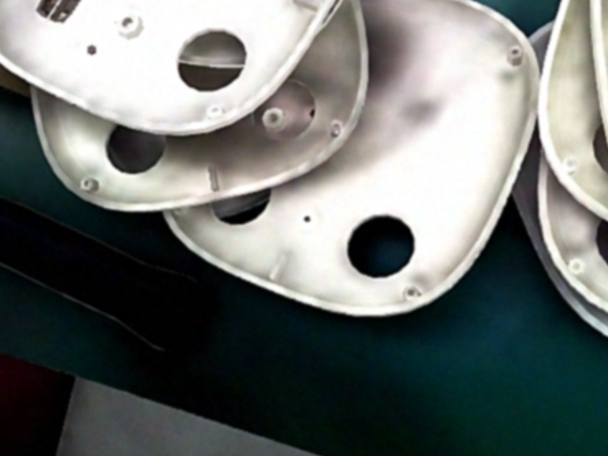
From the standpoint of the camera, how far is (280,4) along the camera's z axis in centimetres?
23.9

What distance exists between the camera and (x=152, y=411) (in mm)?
875

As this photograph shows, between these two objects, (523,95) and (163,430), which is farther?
(163,430)

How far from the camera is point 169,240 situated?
29.9 centimetres

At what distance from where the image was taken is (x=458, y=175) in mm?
252

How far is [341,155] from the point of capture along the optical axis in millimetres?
264

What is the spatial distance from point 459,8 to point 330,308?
10.3cm

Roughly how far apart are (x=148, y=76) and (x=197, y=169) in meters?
0.04

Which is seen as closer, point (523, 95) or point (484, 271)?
point (523, 95)

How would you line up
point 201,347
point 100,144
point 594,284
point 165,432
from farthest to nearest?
point 165,432 → point 201,347 → point 100,144 → point 594,284

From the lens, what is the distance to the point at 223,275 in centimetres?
29.4

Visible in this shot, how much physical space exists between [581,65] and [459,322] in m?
0.09

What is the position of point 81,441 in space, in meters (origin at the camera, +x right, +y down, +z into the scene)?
(-0.231, 0.222, 0.887)

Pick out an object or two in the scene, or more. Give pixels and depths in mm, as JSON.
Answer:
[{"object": "hammer", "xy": [54, 249], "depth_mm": 286}]

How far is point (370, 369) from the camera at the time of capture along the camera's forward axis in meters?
0.28

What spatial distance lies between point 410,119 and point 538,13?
60mm

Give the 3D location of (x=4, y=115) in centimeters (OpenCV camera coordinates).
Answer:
(-11.2, -4.2, 31.8)

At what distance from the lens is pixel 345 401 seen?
281mm
